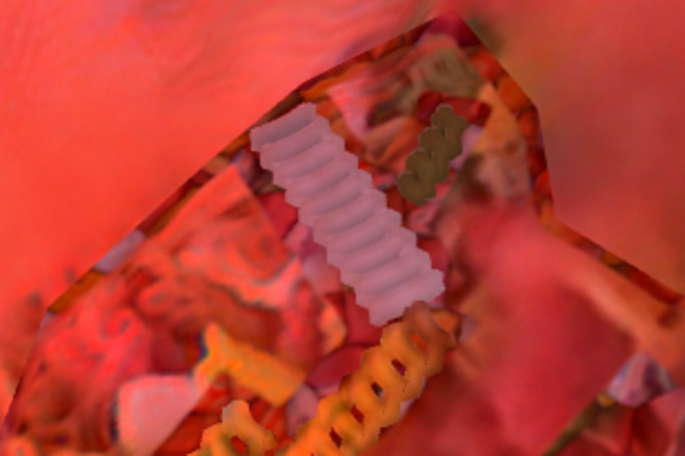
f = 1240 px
The distance from the camera to the pale ridged snack stick at pixel (x=376, y=285) is 24 centimeters.
